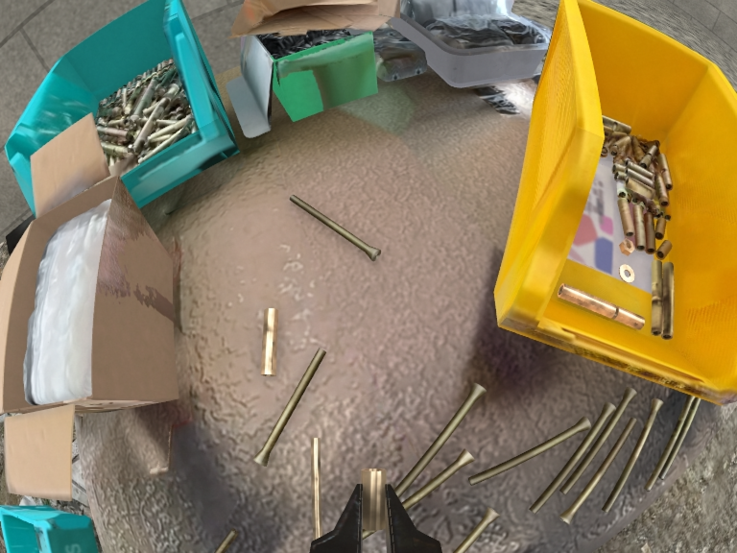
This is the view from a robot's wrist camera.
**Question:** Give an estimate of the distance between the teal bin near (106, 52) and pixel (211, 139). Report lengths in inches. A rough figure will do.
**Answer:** Around 10 inches.

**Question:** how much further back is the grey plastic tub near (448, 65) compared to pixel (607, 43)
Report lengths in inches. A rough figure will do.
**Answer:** Around 3 inches.

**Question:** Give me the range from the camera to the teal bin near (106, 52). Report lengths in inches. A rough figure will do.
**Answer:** Around 9 inches.

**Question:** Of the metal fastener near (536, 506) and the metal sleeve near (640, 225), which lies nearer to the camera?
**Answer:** The metal fastener.

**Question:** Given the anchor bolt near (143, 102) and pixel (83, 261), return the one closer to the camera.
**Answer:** Pixel (83, 261).

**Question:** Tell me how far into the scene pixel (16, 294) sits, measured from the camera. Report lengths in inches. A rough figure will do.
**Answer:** Around 5 inches.

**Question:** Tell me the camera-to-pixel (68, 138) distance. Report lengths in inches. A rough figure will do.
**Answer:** Around 5 inches.

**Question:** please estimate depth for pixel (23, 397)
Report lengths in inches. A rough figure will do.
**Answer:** Around 4 inches.

